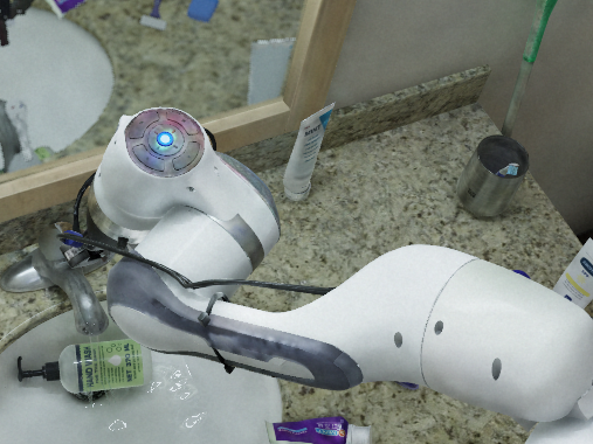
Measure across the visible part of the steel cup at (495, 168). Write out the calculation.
Actual size ~ 12.3 cm
Opposite edges: (473, 213), (511, 138)
Size in the image = sqrt((511 - 473)**2 + (213 - 138)**2) = 84 px
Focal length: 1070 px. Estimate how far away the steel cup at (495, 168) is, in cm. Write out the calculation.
Distance = focal length * actual size / size in the image = 1070 * 12.3 / 84 = 156.7 cm
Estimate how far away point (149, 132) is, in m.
0.929
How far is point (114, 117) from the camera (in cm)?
135.2
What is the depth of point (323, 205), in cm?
158.7
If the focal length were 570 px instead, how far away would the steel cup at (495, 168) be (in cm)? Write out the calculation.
Distance = focal length * actual size / size in the image = 570 * 12.3 / 84 = 83.5 cm
